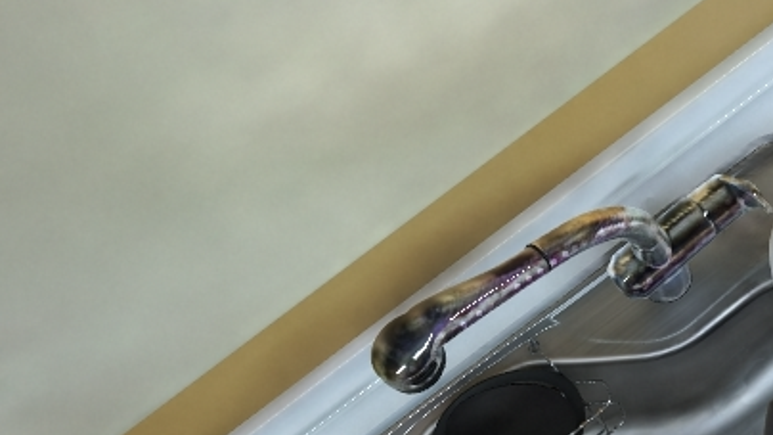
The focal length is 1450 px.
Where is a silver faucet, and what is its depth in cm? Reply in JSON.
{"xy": [682, 236], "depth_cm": 134.0}
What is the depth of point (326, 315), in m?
1.347
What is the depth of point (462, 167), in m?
0.706
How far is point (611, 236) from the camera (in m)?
1.230
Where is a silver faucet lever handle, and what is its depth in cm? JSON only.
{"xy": [722, 198], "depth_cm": 134.3}
